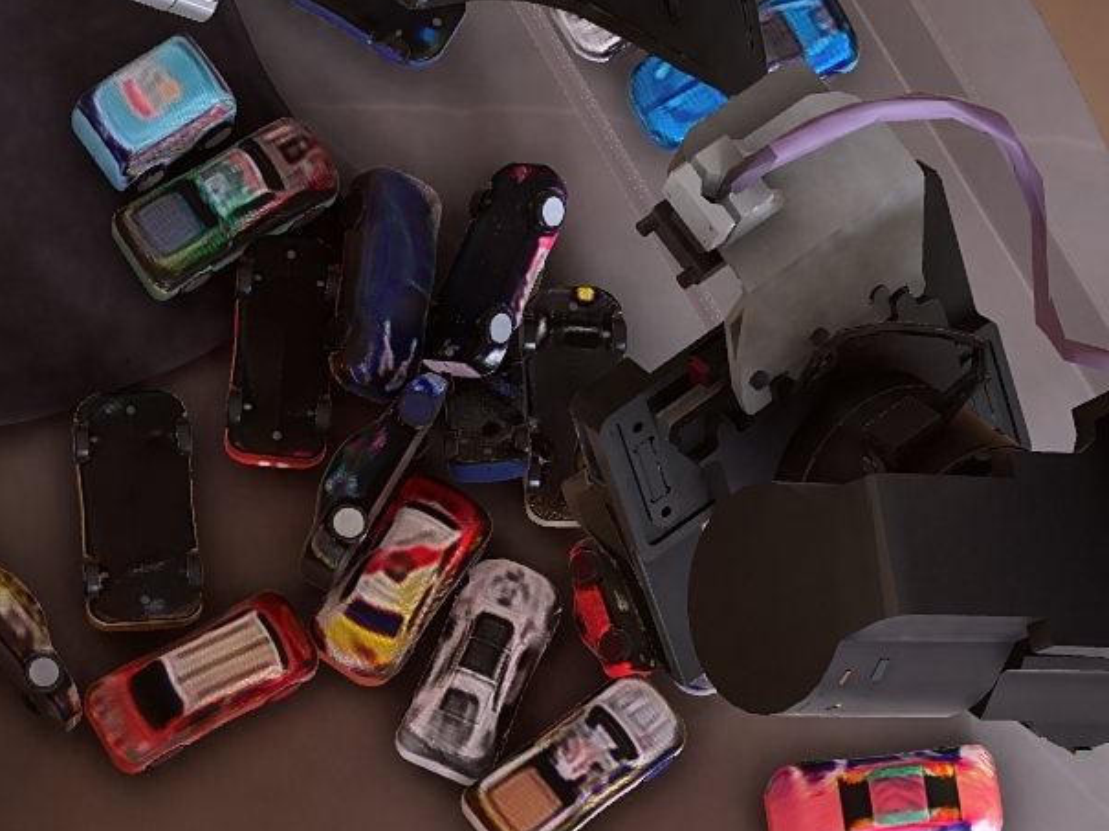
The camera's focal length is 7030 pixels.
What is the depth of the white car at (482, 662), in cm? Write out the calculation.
Real size ≈ 6.7 cm
Endpoints: (435, 771), (525, 566)
Apparent size = √((525 - 435)² + (771 - 566)²) = 224 px
Depth = focal length · real size / apparent size = 7030 · 6.7 / 224 = 210.3 cm
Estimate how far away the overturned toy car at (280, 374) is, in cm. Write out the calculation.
Real size ≈ 6.9 cm
Endpoints: (274, 465), (290, 236)
Apparent size = √((290 - 274)² + (465 - 236)²) = 230 px
Depth = focal length · real size / apparent size = 7030 · 6.9 / 230 = 210.9 cm
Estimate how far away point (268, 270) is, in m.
2.049
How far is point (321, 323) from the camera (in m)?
2.045
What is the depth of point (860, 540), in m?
1.674
